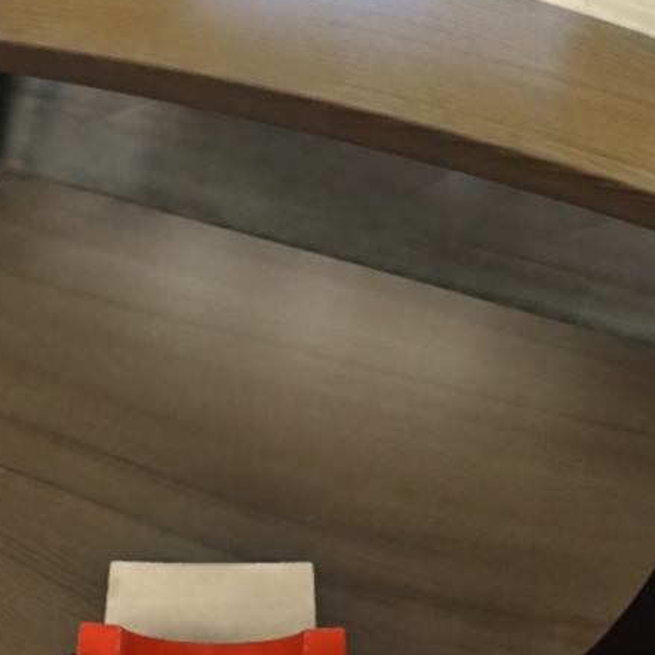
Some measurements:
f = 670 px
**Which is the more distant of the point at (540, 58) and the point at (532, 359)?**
the point at (532, 359)

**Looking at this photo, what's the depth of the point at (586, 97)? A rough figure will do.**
10 inches

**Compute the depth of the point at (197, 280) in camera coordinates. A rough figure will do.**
13 inches

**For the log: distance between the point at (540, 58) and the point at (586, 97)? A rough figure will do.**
1 inch

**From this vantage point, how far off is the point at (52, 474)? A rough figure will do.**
10 inches

